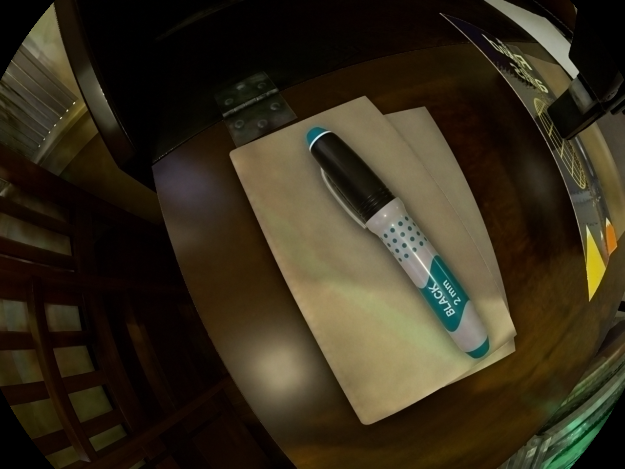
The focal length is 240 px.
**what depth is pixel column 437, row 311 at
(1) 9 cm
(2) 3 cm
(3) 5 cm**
(1)

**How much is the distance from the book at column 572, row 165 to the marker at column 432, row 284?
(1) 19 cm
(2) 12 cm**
(2)

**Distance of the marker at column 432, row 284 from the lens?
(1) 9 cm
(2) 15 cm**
(1)

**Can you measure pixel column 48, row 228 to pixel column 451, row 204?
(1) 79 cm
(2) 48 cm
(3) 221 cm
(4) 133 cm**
(1)

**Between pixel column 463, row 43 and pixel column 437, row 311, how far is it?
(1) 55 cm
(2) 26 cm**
(2)

